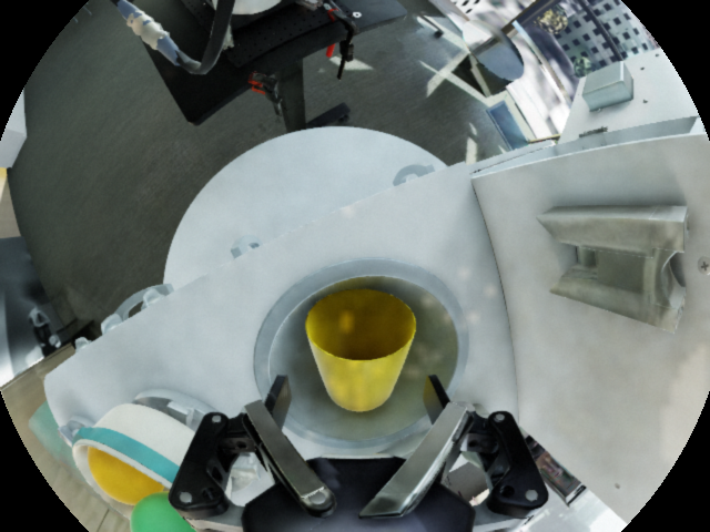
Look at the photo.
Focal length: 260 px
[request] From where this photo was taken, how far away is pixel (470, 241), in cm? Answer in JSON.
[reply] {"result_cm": 17.7}
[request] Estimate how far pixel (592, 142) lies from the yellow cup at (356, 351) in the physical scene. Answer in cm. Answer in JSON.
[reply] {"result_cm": 39.1}
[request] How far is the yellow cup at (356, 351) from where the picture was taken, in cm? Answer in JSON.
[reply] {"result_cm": 23.5}
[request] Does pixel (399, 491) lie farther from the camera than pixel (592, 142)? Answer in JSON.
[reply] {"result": false}
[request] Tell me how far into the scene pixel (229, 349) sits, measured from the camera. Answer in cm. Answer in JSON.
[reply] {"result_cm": 15.9}
